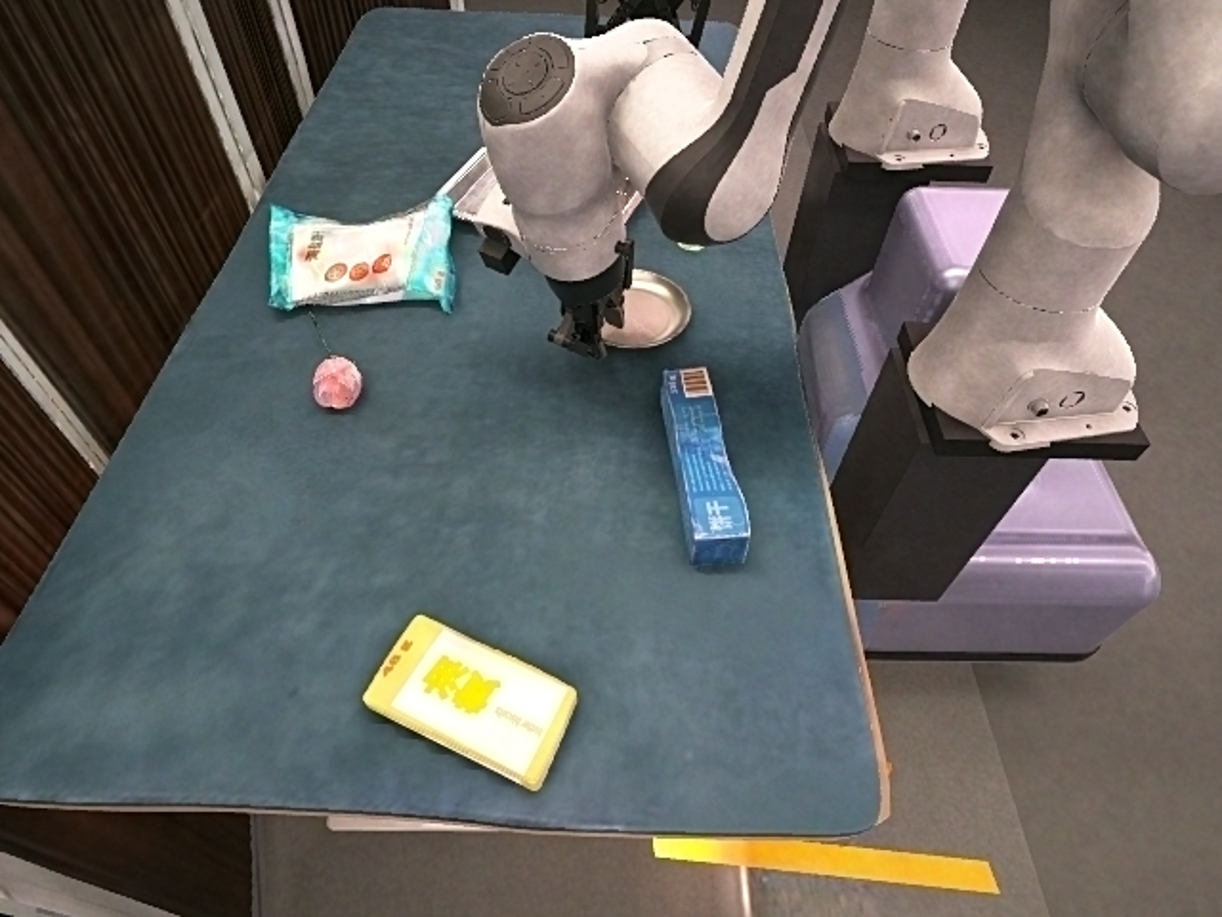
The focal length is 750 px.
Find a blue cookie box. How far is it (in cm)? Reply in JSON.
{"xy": [699, 490], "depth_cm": 65.2}
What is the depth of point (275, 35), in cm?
135.2
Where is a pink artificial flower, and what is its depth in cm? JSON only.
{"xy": [338, 381], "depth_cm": 73.1}
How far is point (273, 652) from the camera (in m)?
0.599
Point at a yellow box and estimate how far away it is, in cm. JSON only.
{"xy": [505, 705], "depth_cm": 55.8}
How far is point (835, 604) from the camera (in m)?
0.639
